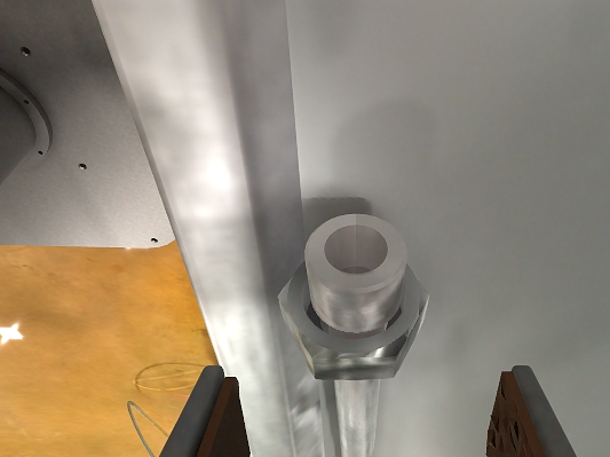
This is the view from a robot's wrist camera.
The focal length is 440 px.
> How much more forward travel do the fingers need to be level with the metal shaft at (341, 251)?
2in
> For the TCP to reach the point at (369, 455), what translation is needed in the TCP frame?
0in to the right, 6in down, 4in forward
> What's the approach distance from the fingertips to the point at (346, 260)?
2in
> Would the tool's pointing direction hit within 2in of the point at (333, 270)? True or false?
true
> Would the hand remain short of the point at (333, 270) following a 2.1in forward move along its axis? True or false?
false
